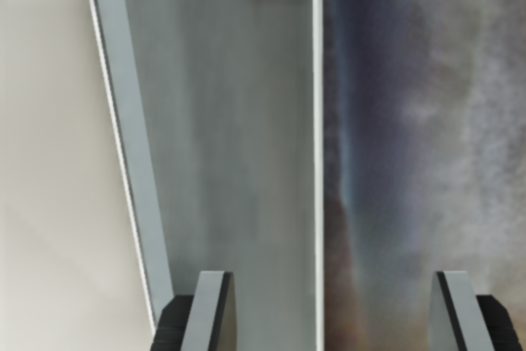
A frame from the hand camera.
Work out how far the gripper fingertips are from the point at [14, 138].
roughly 0.147 meters
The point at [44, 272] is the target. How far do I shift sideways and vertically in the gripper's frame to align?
0.106 meters to the left; 0.061 meters down
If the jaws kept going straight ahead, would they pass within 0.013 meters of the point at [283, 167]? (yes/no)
no
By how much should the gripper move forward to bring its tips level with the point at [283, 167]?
roughly 0.125 meters
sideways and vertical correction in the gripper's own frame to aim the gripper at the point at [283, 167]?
0.015 meters to the left; 0.027 meters down
